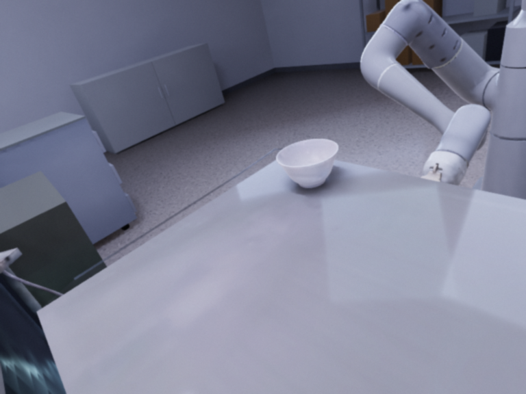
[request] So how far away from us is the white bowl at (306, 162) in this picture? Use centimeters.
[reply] Around 72.1 centimetres
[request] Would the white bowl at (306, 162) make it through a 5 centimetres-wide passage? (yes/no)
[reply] No
